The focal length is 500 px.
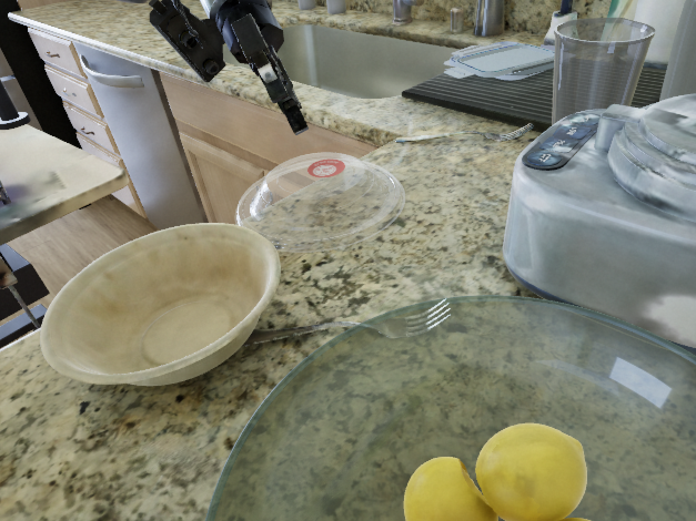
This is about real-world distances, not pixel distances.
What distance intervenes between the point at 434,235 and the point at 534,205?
17.5 centimetres

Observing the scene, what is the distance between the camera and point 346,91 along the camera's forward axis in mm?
1594

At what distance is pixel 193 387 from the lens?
44.2cm

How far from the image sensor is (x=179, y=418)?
1.371ft

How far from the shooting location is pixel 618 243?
369 millimetres

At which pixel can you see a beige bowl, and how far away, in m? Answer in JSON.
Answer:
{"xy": [129, 308], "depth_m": 0.517}

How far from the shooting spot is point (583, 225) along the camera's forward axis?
383 millimetres

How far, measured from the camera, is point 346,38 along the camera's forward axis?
1.494m

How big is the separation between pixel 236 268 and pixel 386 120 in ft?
1.485

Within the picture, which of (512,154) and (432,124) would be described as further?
(432,124)

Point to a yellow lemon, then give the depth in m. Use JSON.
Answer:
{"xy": [533, 480], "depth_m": 0.258}

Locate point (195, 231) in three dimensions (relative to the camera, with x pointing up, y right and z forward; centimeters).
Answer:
(3.1, -15.8, 53.5)

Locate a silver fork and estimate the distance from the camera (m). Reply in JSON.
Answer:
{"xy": [268, 335], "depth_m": 0.474}

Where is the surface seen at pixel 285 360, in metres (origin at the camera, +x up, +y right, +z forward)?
(-0.090, -0.055, 0.453)

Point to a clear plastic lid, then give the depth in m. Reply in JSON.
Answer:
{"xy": [355, 207], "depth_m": 0.600}

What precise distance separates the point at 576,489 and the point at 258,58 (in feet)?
1.747

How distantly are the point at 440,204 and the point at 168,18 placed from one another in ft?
1.306

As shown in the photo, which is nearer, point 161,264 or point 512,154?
point 161,264

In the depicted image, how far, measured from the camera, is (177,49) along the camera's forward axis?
2.172 ft

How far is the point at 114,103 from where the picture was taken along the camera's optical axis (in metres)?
1.786

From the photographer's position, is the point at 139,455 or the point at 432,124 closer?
the point at 139,455
